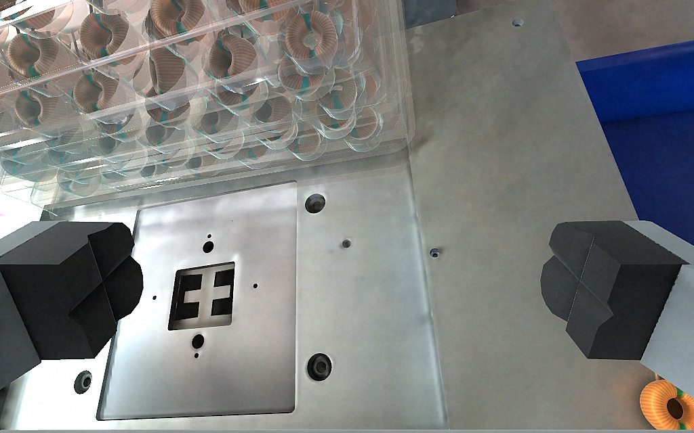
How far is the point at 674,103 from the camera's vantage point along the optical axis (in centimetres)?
35.0

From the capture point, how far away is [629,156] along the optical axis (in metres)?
0.354

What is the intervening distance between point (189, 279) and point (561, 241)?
0.262m

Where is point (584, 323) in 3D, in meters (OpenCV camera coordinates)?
(0.038, 0.017, 0.060)

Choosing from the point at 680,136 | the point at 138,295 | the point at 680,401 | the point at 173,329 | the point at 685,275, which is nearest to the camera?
the point at 685,275

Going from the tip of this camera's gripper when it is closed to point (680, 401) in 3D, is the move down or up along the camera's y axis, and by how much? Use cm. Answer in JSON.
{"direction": "down", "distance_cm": 6.7}

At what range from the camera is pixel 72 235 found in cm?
6.0

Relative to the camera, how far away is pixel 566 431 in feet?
0.070

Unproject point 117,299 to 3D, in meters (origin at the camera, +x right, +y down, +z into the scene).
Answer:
(-0.041, 0.015, 0.067)

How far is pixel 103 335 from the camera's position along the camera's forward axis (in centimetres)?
6.2

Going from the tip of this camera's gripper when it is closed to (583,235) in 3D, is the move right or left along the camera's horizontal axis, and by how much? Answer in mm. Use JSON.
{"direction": "right", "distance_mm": 40}

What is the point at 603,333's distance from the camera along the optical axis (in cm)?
5.7

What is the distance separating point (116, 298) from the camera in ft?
0.218

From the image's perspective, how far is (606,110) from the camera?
36.0cm

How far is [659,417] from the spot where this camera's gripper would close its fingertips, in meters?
0.156

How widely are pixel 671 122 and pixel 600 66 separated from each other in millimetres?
107

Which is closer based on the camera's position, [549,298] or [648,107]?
[549,298]

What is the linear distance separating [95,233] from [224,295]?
0.664 ft

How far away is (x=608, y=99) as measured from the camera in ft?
1.140

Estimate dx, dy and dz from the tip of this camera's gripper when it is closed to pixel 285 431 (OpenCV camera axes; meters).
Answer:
(-0.003, 0.005, -0.051)

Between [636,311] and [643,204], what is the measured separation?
1.174 feet

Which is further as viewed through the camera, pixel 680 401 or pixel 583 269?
pixel 680 401

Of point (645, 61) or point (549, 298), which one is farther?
point (645, 61)

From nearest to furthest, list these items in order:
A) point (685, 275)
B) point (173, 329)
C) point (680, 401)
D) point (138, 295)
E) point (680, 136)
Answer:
1. point (685, 275)
2. point (138, 295)
3. point (680, 401)
4. point (173, 329)
5. point (680, 136)

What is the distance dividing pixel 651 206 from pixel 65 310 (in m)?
0.418

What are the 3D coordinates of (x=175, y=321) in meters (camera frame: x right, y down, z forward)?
(-0.117, 0.071, 0.255)
